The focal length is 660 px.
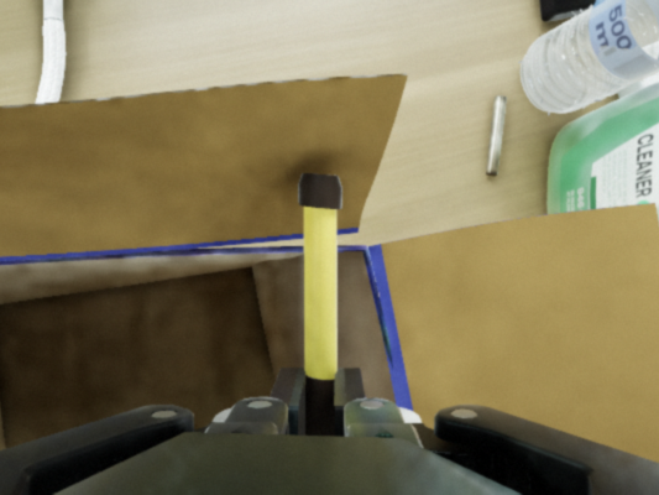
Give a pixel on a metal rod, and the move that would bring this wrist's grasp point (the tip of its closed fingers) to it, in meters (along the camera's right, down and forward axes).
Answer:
(496, 150), offset (0.129, -0.117, 0.314)

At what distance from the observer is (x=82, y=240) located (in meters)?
0.182

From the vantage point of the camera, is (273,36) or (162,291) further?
(273,36)

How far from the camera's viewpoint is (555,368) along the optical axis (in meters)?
0.198

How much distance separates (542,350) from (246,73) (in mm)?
317

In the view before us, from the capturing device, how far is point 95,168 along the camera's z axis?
156mm

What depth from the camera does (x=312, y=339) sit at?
173mm

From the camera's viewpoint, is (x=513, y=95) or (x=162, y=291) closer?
(x=162, y=291)

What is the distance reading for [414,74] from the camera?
0.489 meters

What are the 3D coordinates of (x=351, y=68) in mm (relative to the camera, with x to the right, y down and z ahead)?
(16, -129, 474)

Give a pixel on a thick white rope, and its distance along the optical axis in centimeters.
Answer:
(56, 31), 40.1 centimeters

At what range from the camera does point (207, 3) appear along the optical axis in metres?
0.447

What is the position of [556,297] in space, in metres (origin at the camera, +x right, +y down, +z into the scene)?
(0.068, 0.015, 0.196)

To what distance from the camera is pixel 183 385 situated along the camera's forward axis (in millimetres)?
413

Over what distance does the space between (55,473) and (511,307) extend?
0.138m

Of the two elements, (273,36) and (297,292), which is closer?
(297,292)

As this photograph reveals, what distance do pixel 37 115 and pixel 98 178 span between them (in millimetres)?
26

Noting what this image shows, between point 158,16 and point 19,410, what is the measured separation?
0.857 ft

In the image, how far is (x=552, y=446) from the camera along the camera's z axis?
11.3cm
